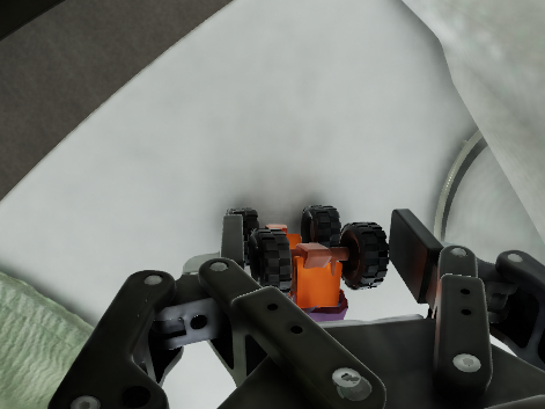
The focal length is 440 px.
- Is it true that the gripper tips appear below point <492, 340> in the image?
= no
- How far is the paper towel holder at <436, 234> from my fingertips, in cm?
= 10.9
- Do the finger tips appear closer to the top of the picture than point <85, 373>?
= yes
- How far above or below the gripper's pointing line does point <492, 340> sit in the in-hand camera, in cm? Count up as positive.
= -13.8
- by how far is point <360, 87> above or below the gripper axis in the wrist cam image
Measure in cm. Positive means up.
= 5.2
